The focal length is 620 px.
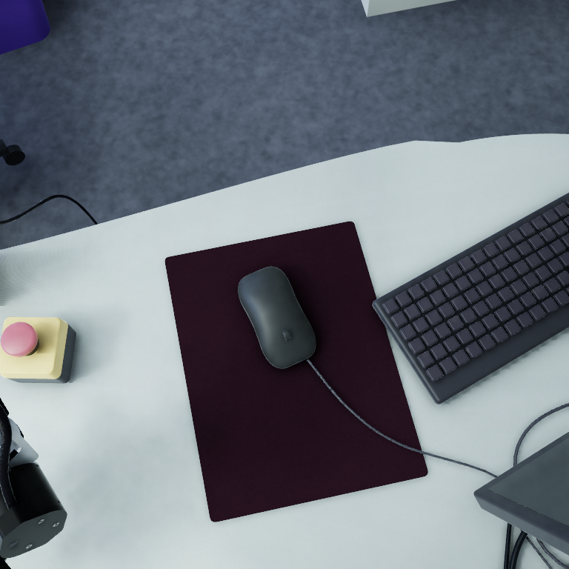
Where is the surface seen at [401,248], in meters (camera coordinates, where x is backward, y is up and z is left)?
(-0.827, 0.048, -0.156)

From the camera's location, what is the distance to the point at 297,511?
717 millimetres

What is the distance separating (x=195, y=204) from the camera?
33.73 inches

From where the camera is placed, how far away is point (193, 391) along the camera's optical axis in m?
0.765

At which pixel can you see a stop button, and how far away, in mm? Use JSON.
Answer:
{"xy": [24, 350], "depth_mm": 700}

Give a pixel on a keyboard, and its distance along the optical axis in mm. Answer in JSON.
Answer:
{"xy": [493, 293], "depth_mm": 783}

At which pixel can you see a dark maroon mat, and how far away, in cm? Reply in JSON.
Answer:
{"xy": [285, 453], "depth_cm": 73.7}

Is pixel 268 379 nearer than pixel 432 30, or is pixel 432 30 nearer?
pixel 268 379

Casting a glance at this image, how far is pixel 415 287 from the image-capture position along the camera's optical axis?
2.570ft

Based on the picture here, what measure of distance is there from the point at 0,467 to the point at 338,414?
15.47 inches

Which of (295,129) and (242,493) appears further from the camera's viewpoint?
(295,129)

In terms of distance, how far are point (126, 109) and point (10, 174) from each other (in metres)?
0.374

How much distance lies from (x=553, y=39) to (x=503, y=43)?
0.495ft

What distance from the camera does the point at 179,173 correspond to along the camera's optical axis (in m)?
1.721

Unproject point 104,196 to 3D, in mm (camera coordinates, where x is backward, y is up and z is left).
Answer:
(-1702, 241, 494)

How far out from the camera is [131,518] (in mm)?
719

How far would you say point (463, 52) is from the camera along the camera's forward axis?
1.839 metres

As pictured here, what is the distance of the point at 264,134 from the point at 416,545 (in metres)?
1.296

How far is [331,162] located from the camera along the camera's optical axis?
2.868 feet

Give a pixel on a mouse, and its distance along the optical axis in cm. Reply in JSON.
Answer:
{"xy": [261, 307], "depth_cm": 75.8}

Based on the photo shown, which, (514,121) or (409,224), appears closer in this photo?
(409,224)
